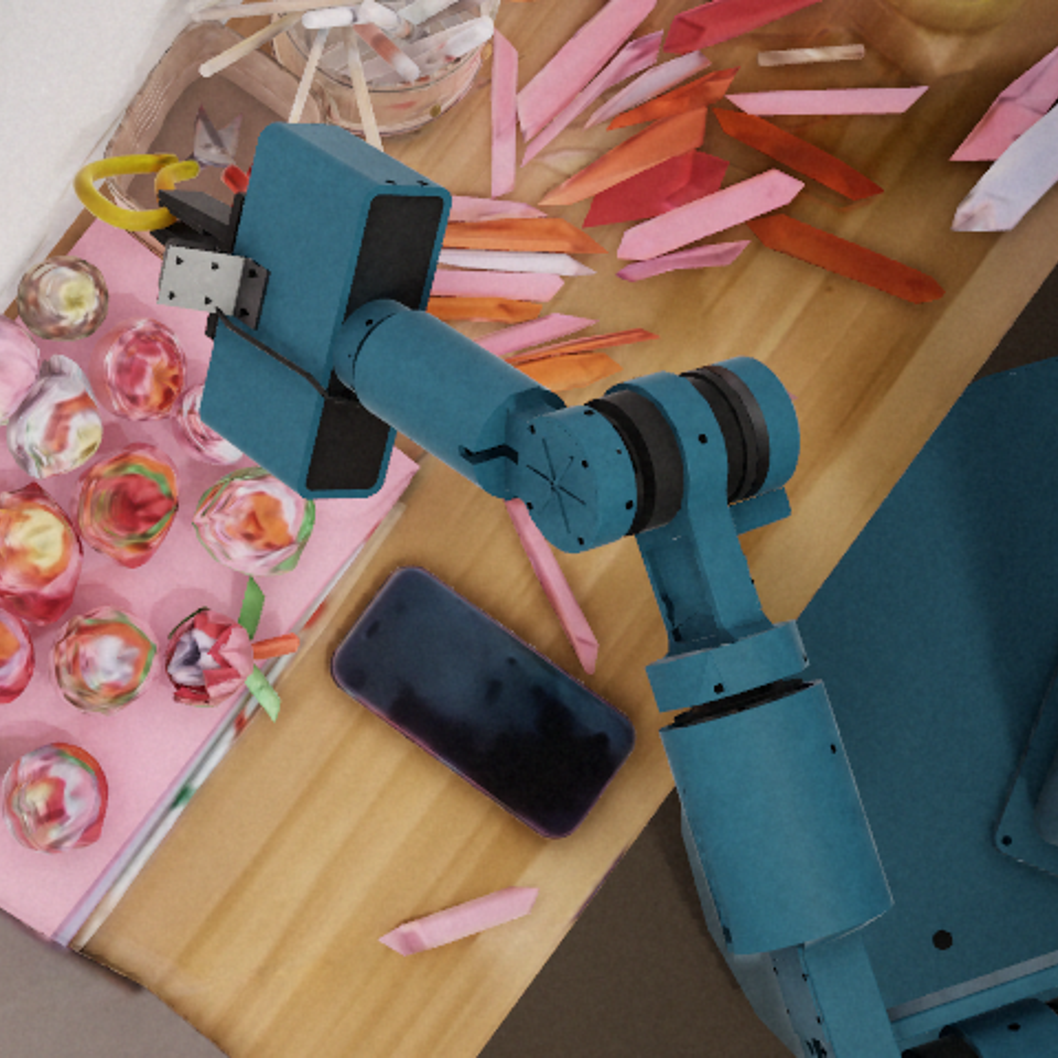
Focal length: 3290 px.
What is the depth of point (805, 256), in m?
1.69
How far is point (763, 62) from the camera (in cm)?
169.6
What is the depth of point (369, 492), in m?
1.43
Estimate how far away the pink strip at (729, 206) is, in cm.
169.6
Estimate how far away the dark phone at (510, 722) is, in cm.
165.0
